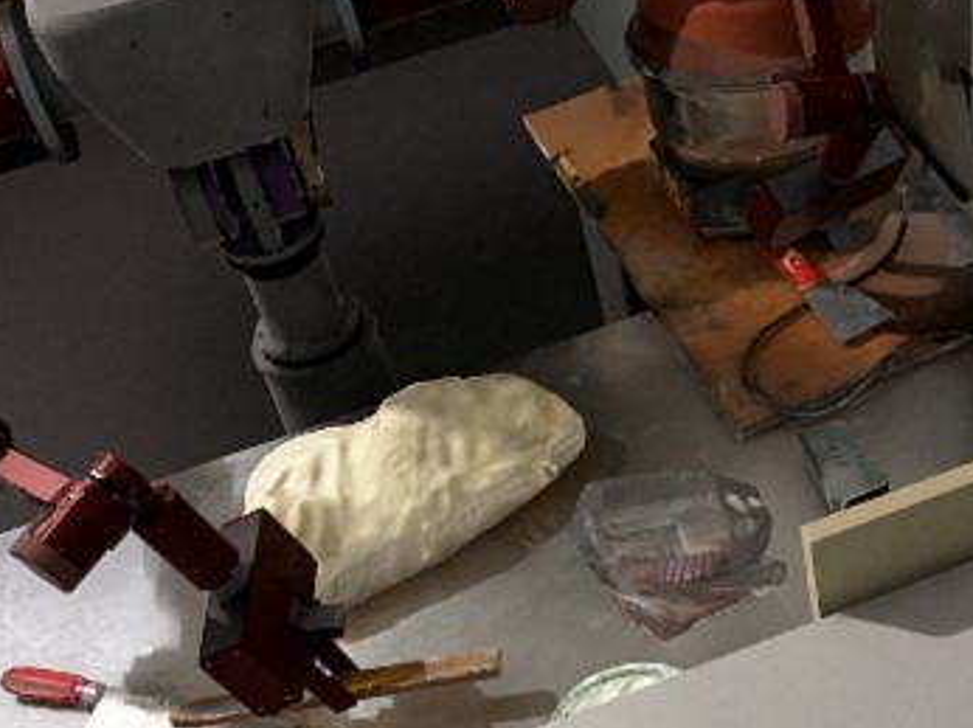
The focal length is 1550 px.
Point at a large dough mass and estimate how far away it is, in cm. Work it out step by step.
Pixel: (428, 476)
Endpoints: (382, 405), (457, 550)
Size in the image = sqrt((457 - 382)^2 + (550 - 405)^2) = 163 px
Real size ≈ 16.7 cm
Distance = focal length * real size / size in the image = 1550 * 16.7 / 163 = 158.8 cm
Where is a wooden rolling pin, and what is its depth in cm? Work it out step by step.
Pixel: (434, 678)
Endpoints: (343, 688), (506, 661)
Size in the image = sqrt((506 - 343)^2 + (688 - 661)^2) = 165 px
Real size ≈ 14.9 cm
Distance = focal length * real size / size in the image = 1550 * 14.9 / 165 = 140.0 cm
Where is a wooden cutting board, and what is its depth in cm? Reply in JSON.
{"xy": [718, 324], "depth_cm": 174.6}
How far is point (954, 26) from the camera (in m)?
1.743
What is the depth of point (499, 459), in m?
1.559
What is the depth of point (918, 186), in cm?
187.4
